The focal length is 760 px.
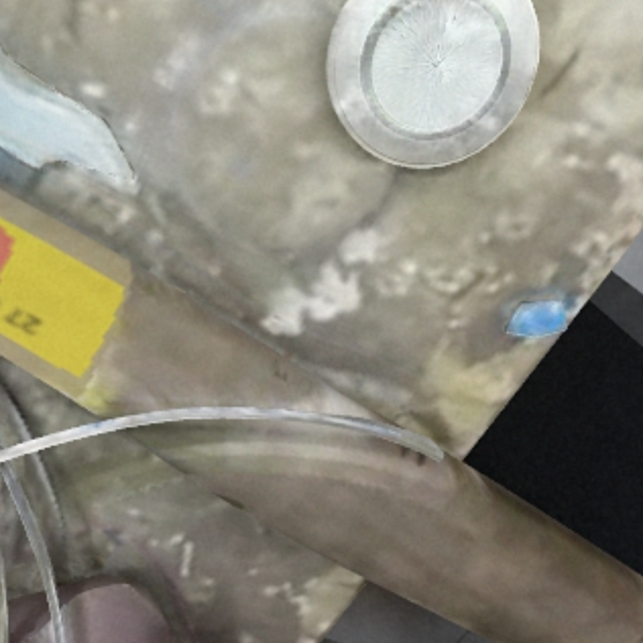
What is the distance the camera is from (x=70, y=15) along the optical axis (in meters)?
0.14

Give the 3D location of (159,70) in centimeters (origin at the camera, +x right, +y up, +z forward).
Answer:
(-3.1, 4.8, 14.3)

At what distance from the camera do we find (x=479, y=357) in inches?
7.02

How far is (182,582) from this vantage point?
0.644ft

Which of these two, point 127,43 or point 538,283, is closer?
point 127,43

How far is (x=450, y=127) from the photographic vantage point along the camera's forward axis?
14.9 centimetres

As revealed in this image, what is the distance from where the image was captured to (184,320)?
13.7 centimetres

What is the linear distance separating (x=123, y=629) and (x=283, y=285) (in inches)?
3.50

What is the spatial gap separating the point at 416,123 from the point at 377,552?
88 millimetres

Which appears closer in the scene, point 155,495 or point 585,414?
point 155,495

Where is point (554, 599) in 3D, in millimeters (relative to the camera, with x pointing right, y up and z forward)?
(52, -63, 178)

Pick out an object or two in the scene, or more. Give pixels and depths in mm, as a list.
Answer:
- small white cap (446, 37): 141 mm

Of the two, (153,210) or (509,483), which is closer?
(153,210)

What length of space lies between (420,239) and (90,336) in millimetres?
73

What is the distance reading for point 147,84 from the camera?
0.14 meters

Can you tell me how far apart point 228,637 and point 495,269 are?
4.81 inches

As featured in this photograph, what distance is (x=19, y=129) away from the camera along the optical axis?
14.1 centimetres

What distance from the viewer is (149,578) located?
0.638 ft
